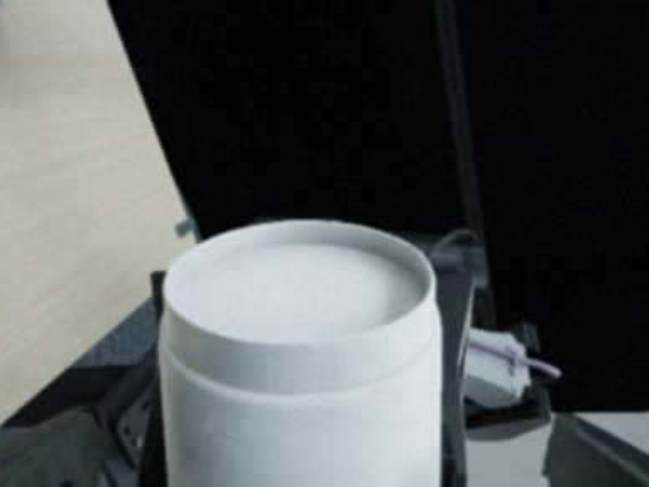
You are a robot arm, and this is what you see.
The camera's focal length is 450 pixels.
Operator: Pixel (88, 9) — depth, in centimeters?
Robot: 55.2 centimetres
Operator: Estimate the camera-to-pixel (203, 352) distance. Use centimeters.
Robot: 8.1 centimetres
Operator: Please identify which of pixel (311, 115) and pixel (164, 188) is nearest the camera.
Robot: Pixel (164, 188)
